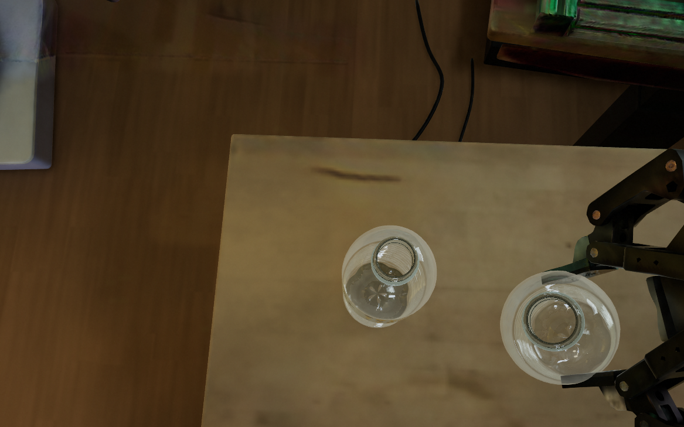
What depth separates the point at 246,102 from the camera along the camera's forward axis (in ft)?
5.132

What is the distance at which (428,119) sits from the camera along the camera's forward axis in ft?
5.030

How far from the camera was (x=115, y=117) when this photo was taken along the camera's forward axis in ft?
5.120

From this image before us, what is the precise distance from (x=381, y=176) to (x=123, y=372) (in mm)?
1061

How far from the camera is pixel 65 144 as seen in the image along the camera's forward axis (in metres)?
1.544

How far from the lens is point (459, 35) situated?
63.08 inches

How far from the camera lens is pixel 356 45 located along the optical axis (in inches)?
63.02

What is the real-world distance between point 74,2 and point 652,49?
1.483 metres

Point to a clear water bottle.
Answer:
(565, 335)

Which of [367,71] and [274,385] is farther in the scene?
[367,71]

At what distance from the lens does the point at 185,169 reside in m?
1.519

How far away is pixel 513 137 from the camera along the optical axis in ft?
5.001

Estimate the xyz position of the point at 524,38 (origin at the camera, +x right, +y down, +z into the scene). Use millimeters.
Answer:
(221, -211, 742)

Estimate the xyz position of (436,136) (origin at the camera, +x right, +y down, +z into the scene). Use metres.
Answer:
(0.236, -0.191, 1.529)

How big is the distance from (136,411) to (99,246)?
1.313 feet

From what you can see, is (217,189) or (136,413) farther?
(217,189)

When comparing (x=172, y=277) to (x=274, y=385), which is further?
(x=172, y=277)

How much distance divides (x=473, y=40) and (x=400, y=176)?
3.771 feet
